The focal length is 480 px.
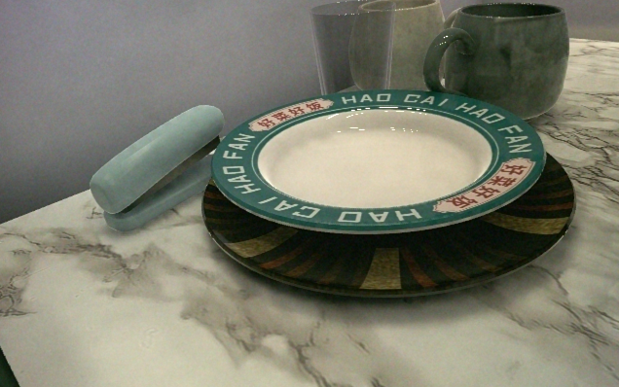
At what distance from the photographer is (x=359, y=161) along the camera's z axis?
1.065 feet

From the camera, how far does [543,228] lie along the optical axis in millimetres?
245

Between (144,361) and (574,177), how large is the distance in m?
0.282

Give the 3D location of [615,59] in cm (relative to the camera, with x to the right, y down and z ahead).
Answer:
(34.6, -15.1, 53.1)

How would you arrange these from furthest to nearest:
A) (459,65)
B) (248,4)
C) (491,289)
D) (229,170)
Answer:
(248,4), (459,65), (229,170), (491,289)

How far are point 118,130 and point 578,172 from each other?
0.365 meters

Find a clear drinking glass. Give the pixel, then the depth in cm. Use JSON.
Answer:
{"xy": [356, 48], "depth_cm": 38.4}

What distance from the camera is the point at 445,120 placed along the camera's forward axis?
34.3 centimetres

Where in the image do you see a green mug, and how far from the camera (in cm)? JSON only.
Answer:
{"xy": [528, 83], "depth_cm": 36.5}

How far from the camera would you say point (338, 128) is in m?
0.370

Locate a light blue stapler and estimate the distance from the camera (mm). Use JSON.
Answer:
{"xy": [167, 172], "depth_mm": 318}

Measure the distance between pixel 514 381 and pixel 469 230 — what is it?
9.0cm

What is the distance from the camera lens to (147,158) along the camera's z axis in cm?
30.1

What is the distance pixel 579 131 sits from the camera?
0.374 metres

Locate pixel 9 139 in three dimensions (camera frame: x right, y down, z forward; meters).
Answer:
(-0.228, -0.041, 0.364)

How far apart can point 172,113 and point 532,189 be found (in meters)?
0.318

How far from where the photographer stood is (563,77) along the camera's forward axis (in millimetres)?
377

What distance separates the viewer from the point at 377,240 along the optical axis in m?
0.256

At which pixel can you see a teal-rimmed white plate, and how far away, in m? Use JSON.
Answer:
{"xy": [454, 150], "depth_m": 0.327}

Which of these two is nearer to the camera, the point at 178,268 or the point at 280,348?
the point at 280,348

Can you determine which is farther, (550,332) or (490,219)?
(490,219)
